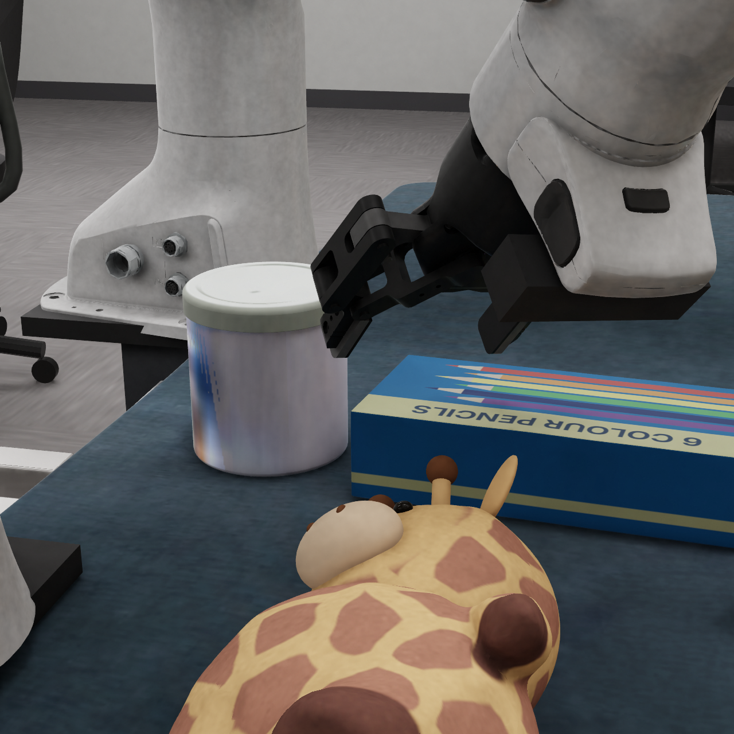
Operator: How far away does the round can at pixel (258, 420) sit from the point where this was shot? Tell me briefly.
Robot: That's 28.7 inches.
Operator: ok so the point at (670, 57) and the point at (293, 245), which one is further away from the camera in this shot
Tell me briefly.
Robot: The point at (293, 245) is the more distant one.
Operator: Estimate the distance from the camera to the point at (46, 315). Tell me briefly.
Robot: Around 38.6 inches.
Operator: what depth is the point at (504, 280) at
Tell me briefly.
Robot: Somewhere near 20.4 inches.
Operator: How far back from the lens is the point at (424, 637)? Tell me briefly.
Robot: About 15.0 inches.
Operator: In this image, which is closer: the point at (459, 406) or the point at (372, 225)? Tell me briefly.
Robot: The point at (372, 225) is in front.
Operator: how far away is the point at (46, 315) from the round can at pixel (258, 420)
Tell me briefly.
Robot: Looks like 12.5 inches.
